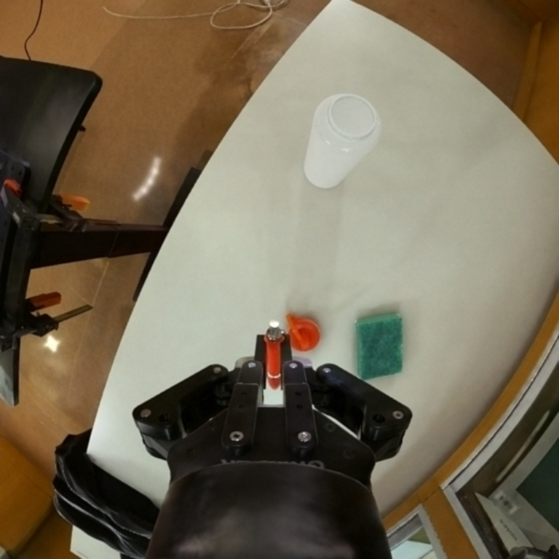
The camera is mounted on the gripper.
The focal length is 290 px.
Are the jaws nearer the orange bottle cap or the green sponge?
the orange bottle cap
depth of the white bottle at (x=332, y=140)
around 186 millimeters
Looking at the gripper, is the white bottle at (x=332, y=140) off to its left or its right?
right
